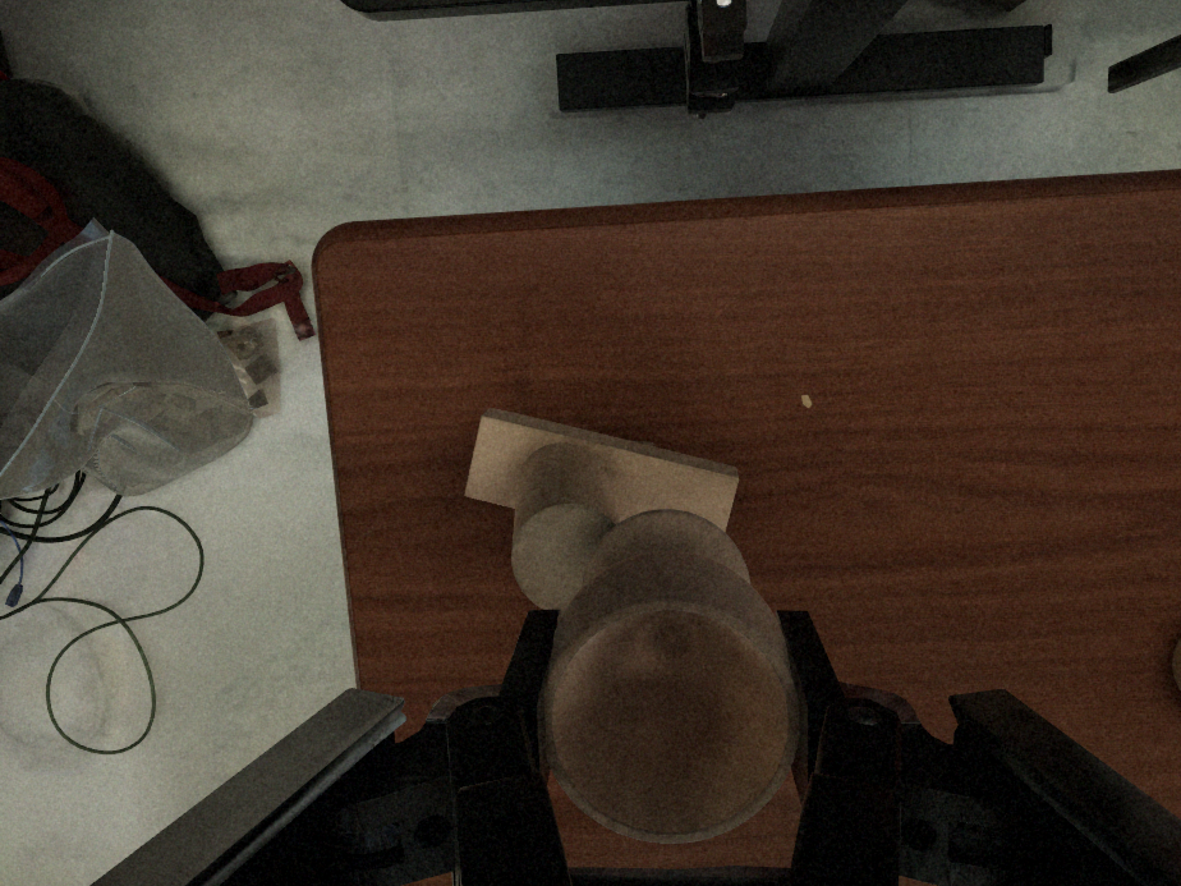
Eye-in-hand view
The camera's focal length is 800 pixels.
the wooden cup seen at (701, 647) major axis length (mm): 69
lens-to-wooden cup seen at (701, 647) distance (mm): 169
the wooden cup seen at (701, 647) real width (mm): 43
